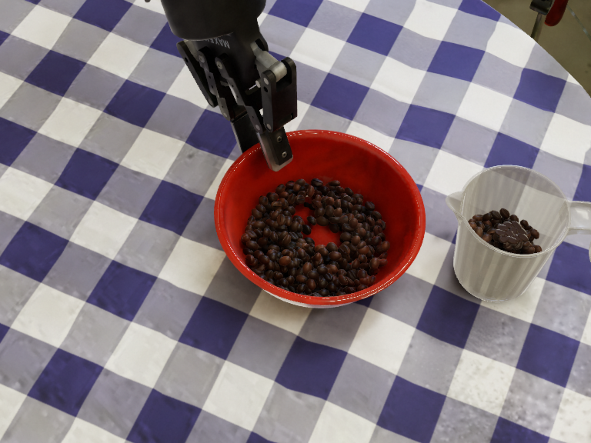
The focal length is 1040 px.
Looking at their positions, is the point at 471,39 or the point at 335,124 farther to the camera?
the point at 471,39

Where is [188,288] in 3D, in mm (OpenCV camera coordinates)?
(-84, 53, 823)

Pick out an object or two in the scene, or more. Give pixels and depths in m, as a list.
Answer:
- clear measuring cup [493,271]: 0.782 m

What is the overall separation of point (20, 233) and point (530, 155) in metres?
0.440

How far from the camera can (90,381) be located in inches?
30.47

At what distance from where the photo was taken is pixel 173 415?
76.2 centimetres

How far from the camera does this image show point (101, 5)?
3.246 ft

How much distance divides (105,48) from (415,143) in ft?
0.979

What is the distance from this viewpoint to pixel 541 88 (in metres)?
0.960

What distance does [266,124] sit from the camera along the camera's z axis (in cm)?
78.2

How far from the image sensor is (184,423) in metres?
0.760

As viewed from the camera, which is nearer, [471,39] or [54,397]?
[54,397]

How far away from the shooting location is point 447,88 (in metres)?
0.954

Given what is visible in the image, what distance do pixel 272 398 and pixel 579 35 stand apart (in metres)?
1.470

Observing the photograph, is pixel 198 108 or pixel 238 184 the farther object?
pixel 198 108

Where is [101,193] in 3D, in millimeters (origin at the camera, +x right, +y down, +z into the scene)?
(-161, -23, 869)

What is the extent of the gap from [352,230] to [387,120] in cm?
13.7

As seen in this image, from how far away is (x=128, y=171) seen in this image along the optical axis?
88.3 centimetres
